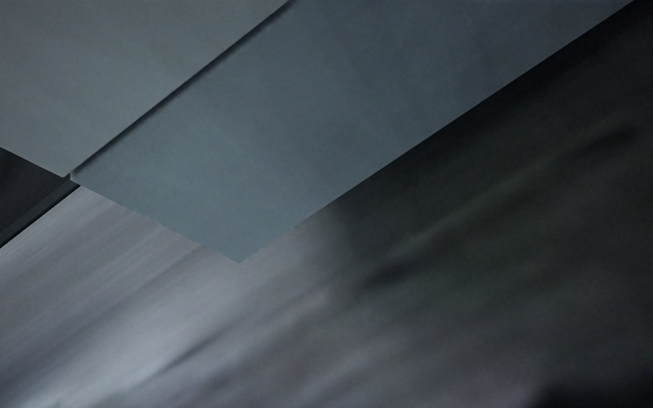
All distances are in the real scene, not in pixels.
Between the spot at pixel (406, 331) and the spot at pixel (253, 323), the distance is 0.164 m.
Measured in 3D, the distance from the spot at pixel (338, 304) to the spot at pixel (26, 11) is 0.316 m.
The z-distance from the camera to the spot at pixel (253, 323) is 0.420 m.
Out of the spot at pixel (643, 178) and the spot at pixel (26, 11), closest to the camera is the spot at pixel (26, 11).
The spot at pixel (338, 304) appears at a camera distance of 0.386 m.
